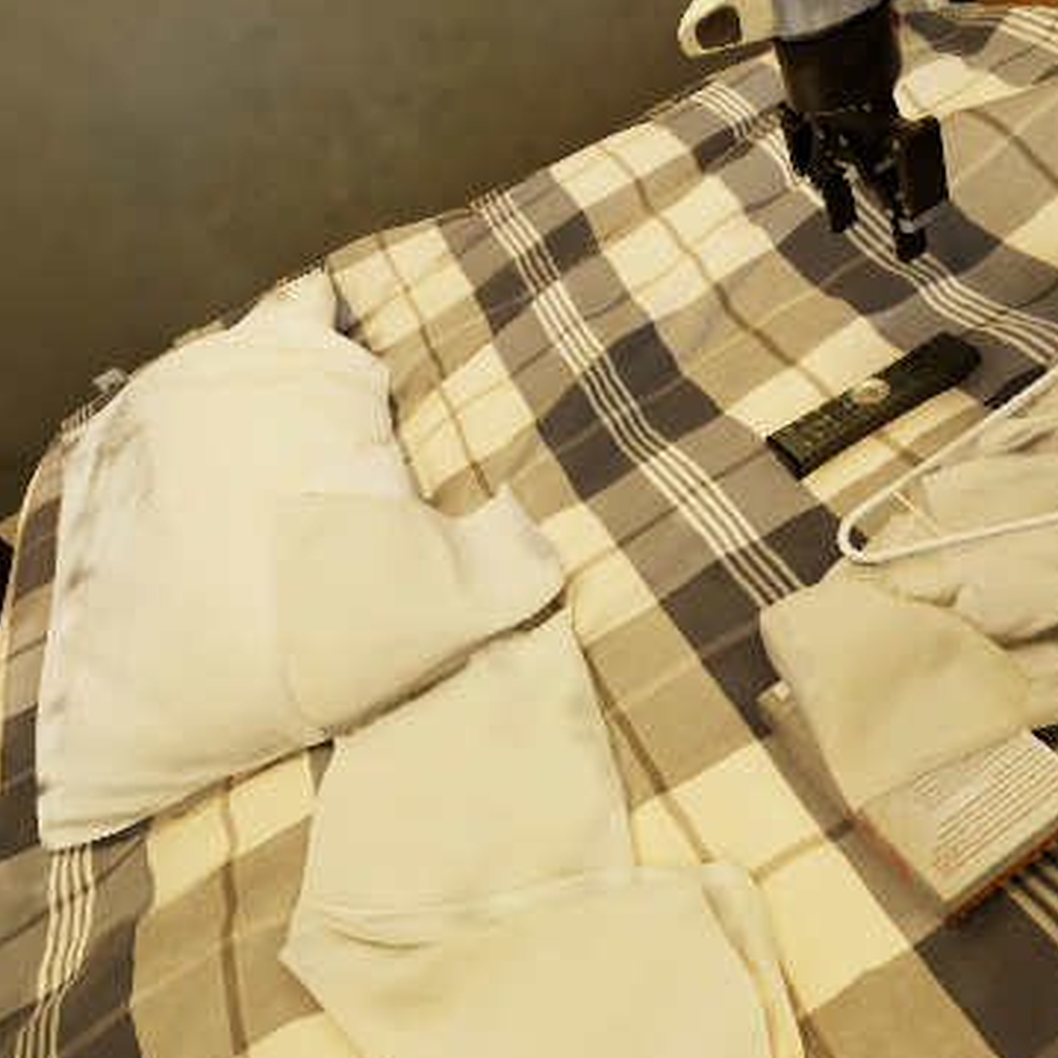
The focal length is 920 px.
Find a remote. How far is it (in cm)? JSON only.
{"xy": [947, 369], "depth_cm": 76.9}
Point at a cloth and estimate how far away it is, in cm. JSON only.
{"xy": [496, 867], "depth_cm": 60.1}
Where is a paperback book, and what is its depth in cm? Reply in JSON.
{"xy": [1015, 806], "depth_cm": 50.8}
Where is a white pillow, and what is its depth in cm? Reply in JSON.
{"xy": [178, 691], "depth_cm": 74.1}
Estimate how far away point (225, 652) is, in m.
0.74
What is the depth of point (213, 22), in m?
2.04
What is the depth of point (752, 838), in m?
0.57
